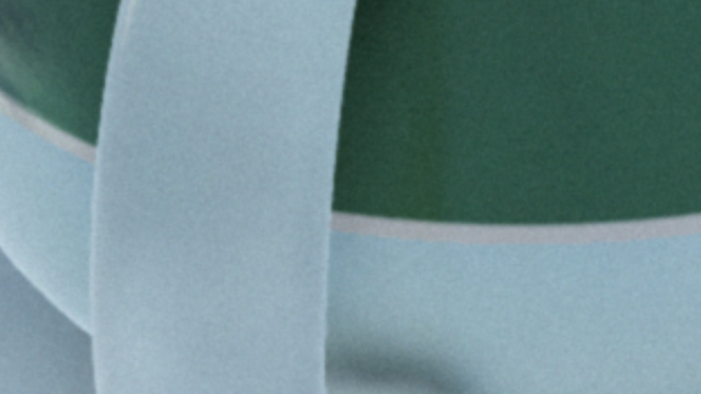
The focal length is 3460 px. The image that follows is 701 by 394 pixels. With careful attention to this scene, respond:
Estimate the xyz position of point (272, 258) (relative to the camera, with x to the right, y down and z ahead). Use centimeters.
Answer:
(-0.5, 0.4, 23.0)

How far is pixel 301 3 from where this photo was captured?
231 millimetres

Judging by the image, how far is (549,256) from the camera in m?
0.269

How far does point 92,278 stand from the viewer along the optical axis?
236mm

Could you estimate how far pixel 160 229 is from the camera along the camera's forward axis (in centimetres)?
23.2

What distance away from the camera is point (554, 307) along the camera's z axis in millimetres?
273

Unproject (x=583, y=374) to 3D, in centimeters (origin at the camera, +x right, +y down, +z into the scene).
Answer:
(1.9, 1.4, 27.8)

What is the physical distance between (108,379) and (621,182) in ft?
0.157

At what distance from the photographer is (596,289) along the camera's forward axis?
27.2cm

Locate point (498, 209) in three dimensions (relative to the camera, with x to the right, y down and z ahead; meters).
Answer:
(0.011, 0.001, 0.266)

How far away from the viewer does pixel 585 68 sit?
10.17 inches

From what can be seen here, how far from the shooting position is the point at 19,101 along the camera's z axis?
0.283 metres

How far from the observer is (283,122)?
230 mm
